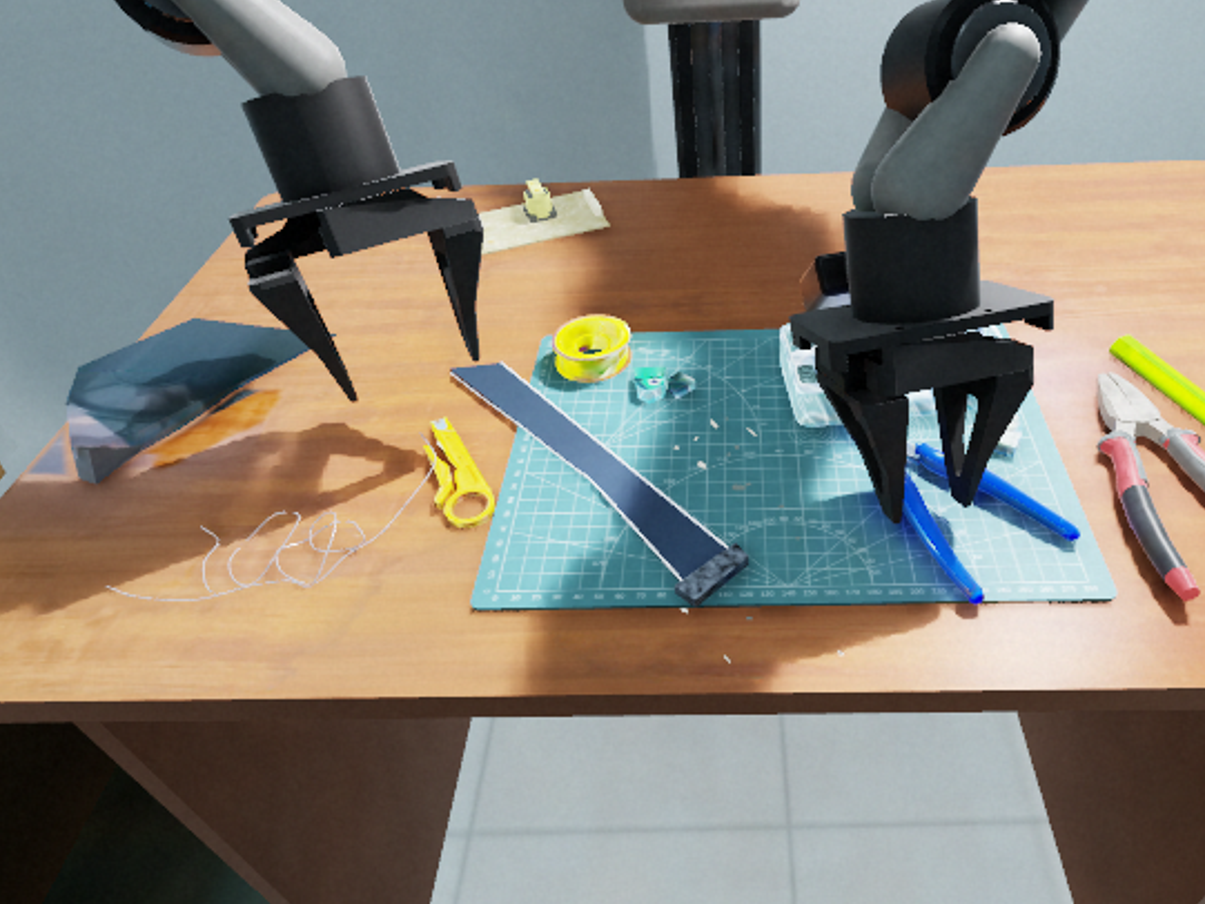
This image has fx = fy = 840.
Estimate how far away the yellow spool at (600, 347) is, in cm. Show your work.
Actual span ~ 4.5 cm
Edges: (554, 351), (627, 345)
Apparent span = sqrt((627 - 554)**2 + (351 - 345)**2) = 73 px
Distance = focal length * actual span / apparent span = 840 * 4.5 / 73 = 51.8 cm
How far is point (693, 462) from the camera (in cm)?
46.5
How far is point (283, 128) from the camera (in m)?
0.37
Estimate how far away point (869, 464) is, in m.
0.41
